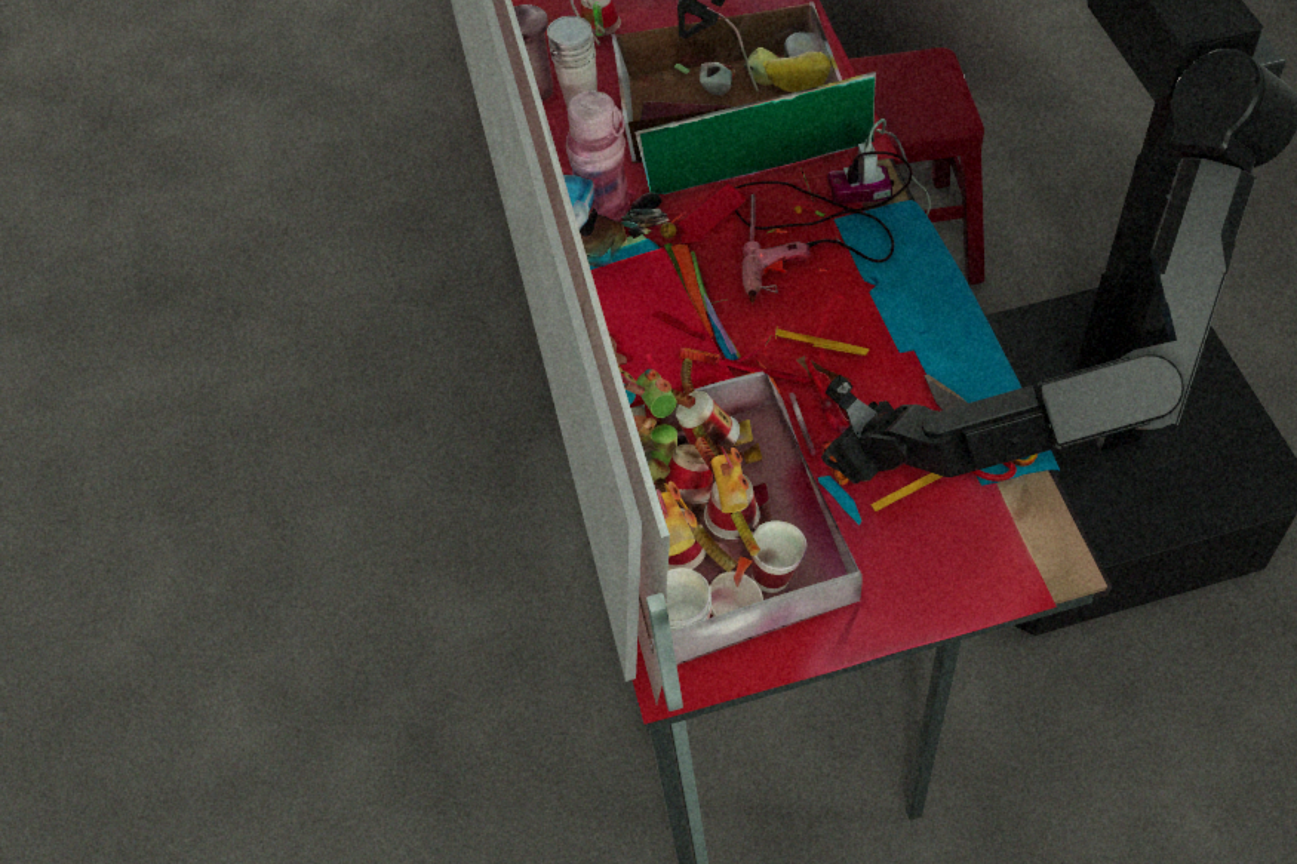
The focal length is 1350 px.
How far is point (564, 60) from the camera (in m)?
2.299
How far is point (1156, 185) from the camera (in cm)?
213.2
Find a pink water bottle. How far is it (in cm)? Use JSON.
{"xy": [606, 154], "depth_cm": 212.2}
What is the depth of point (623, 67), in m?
2.400
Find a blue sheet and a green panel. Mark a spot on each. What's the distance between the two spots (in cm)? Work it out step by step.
Blue sheet: at (946, 307), depth ≈ 212.6 cm
Green panel: at (771, 145), depth ≈ 227.2 cm
Gap in the image plane ≈ 39.1 cm
Depth gap = 227.2 − 212.6 = 14.6 cm
Distance = √(gap in the image plane² + depth gap²) = √(39.1² + 14.6²) = 41.7 cm
